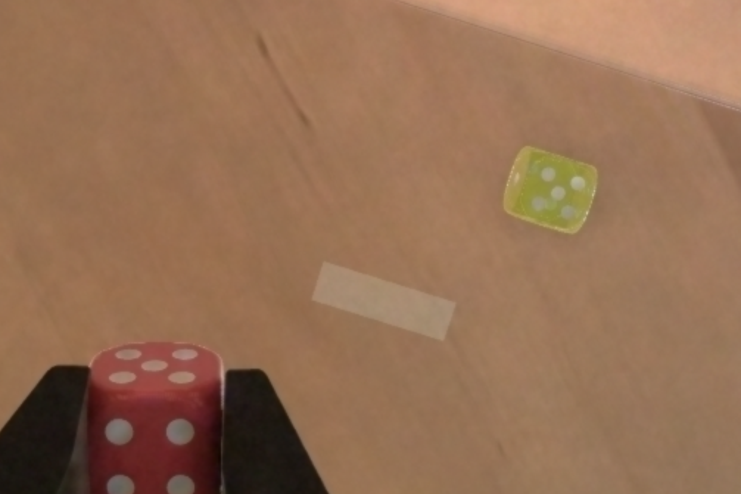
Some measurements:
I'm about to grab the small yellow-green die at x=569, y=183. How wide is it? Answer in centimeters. 1.8 centimeters.
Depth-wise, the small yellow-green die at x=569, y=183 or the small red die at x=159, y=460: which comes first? The small red die.
